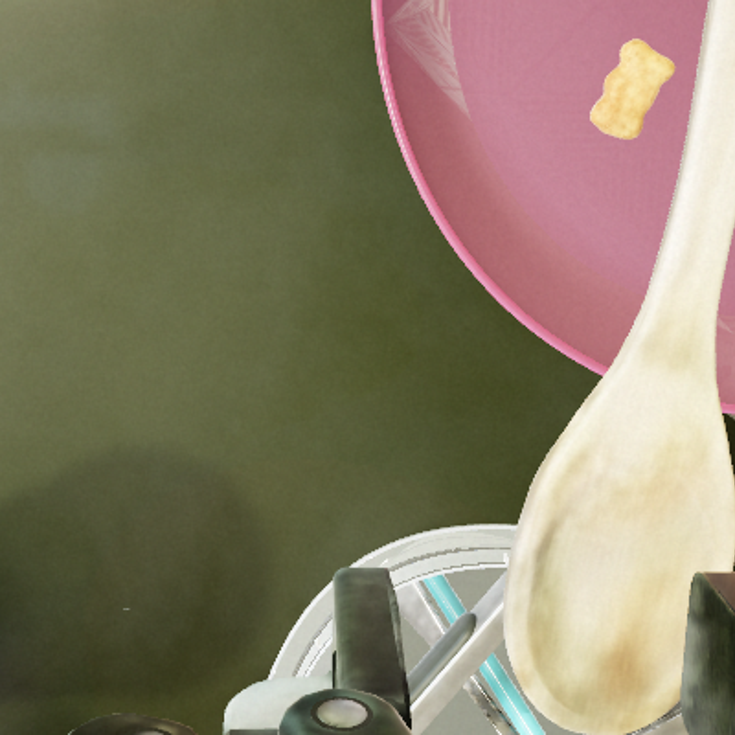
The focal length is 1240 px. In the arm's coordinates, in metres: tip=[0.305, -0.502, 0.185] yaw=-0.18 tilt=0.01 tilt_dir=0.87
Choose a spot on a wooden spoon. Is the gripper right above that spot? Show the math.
Wooden spoon: at (587, 557)
Where the gripper would land: (382, 301)
Error right in the image ≈ 0.034 m
Error up in the image ≈ -0.030 m
Image right, in the arm's axes = (cos(yaw), sin(yaw)) = (cos(-0.18), sin(-0.18)) = (0.984, -0.179)
Image up, in the arm's axes = (-sin(yaw), cos(yaw)) = (0.179, 0.984)
Move = error right × image right + error up × image up = 0.034 × (0.984, -0.179) + (-0.030) × (0.179, 0.984) = (0.028, -0.036) m
New position = tip + move = (0.305, -0.502) + (0.028, -0.036) = (0.333, -0.538) m
Distance to move = √(0.028² + (-0.036)²) = 0.046 m
Lined up (within 0.02 m)? 0.046 ≥ 0.02, so no
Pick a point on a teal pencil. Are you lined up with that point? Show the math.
Teal pencil: at (498, 673)
Where the gripper would land: (382, 301)
Error right in the image ≈ 0.040 m
Error up in the image ≈ -0.121 m
Image right, in the arm's axes = (cos(yaw), sin(yaw)) = (cos(-0.18), sin(-0.18)) = (0.984, -0.179)
Image up, in the arm's axes = (-sin(yaw), cos(yaw)) = (0.179, 0.984)
Move = error right × image right + error up × image up = 0.040 × (0.984, -0.179) + (-0.121) × (0.179, 0.984) = (0.018, -0.126) m
New position = tip + move = (0.305, -0.502) + (0.018, -0.126) = (0.323, -0.628) m
Distance to move = √(0.018² + (-0.126)²) = 0.127 m
Lined up (within 0.02 m)? 0.127 ≥ 0.02, so no
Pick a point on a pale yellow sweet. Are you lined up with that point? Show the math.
Pale yellow sweet: at (616, 120)
Where the gripper would land: (382, 301)
Error right in the image ≈ 0.039 m
Error up in the image ≈ 0.064 m
Image right, in the arm's axes = (cos(yaw), sin(yaw)) = (cos(-0.18), sin(-0.18)) = (0.984, -0.179)
Image up, in the arm's axes = (-sin(yaw), cos(yaw)) = (0.179, 0.984)
Move = error right × image right + error up × image up = 0.039 × (0.984, -0.179) + 0.064 × (0.179, 0.984) = (0.050, 0.056) m
New position = tip + move = (0.305, -0.502) + (0.050, 0.056) = (0.355, -0.446) m
Distance to move = √(0.050² + 0.056²) = 0.075 m
Lined up (within 0.02 m)? 0.075 ≥ 0.02, so no
